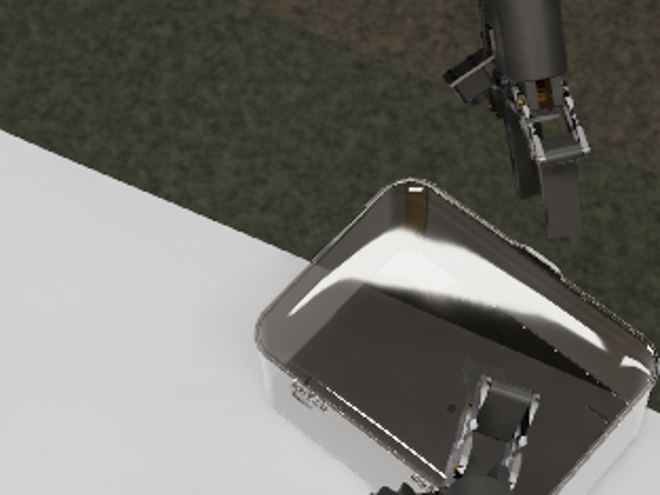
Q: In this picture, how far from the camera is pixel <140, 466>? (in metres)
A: 1.63
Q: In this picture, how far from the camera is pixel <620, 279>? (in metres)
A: 2.46
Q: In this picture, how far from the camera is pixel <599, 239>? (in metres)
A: 2.48
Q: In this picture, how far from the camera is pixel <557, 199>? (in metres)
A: 1.50
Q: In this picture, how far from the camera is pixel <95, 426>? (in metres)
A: 1.64
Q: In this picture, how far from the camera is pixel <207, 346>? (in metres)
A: 1.67
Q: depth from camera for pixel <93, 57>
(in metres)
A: 2.60
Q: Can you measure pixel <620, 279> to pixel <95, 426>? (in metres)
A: 0.94
